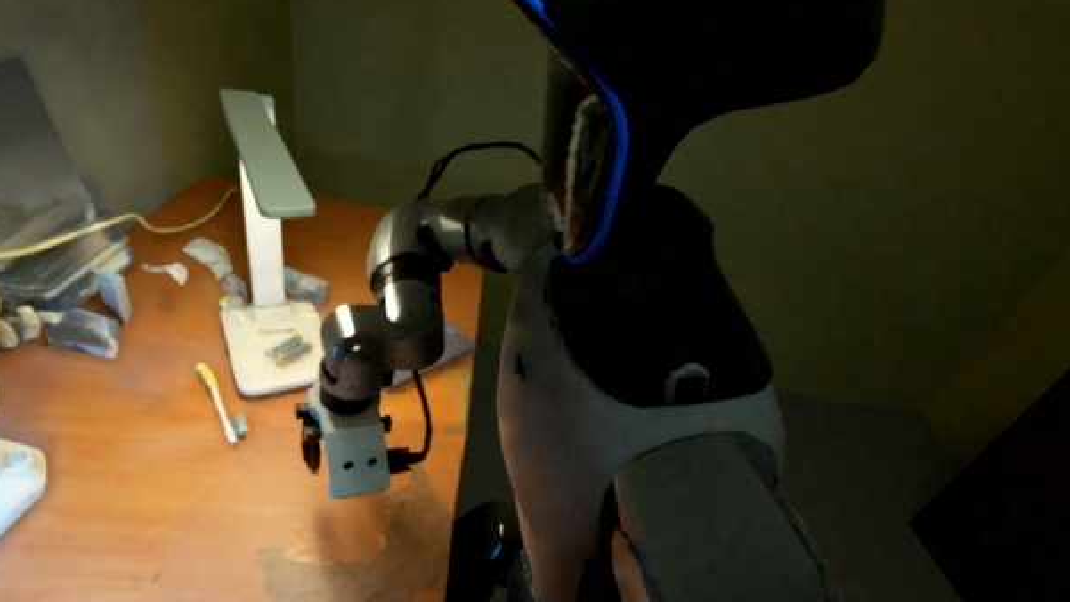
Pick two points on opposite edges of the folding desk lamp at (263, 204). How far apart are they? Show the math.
Actual size ≈ 34.4 cm
Endpoints: (257, 92), (275, 391)
Size in pixels = sqrt((275 - 257)^2 + (391 - 92)^2) = 300 px
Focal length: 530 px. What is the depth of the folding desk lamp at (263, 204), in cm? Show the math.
Distance = focal length * actual size / size in pixels = 530 * 34.4 / 300 = 60.8 cm
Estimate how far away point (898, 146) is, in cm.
162.9
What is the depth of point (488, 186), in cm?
172.6
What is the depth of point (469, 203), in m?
0.471
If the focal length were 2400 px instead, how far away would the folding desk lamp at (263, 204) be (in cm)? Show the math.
Distance = focal length * actual size / size in pixels = 2400 * 34.4 / 300 = 275.2 cm
